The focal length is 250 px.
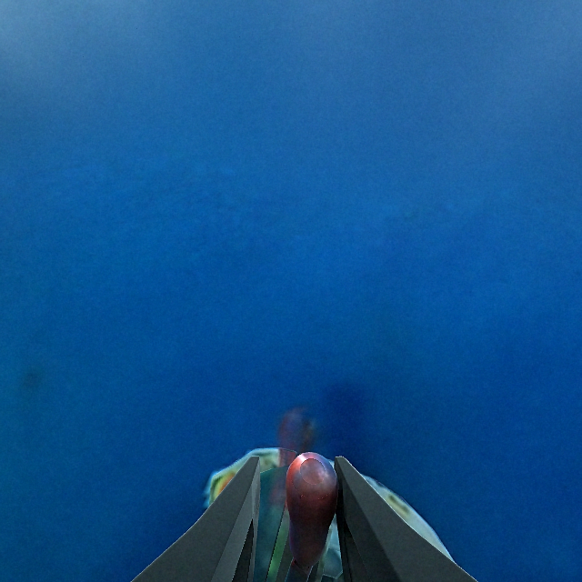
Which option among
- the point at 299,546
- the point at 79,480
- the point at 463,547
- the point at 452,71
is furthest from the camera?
the point at 79,480

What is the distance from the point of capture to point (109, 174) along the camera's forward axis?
0.17 metres

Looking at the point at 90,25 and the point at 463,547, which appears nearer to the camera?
the point at 463,547

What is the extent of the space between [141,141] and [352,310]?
0.565 feet

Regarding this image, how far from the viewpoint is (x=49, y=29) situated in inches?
7.96

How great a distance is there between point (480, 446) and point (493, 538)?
1.35 inches

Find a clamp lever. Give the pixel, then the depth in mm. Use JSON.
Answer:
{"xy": [316, 488], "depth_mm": 62}

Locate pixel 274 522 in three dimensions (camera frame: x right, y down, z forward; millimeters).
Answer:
(-8, 110, 121)

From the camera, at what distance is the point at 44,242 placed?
17.9cm

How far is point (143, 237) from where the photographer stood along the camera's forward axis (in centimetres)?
15.8

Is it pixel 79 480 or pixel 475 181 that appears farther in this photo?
pixel 79 480

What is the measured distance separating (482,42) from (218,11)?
0.15 m

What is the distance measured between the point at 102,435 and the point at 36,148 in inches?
8.33

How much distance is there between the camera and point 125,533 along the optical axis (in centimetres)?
13.9

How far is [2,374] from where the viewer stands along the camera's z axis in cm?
17.5

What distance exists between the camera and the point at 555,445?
98mm

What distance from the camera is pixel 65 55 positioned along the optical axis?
0.19 metres

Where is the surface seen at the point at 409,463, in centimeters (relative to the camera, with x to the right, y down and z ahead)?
(5.1, 7.4, 11.0)
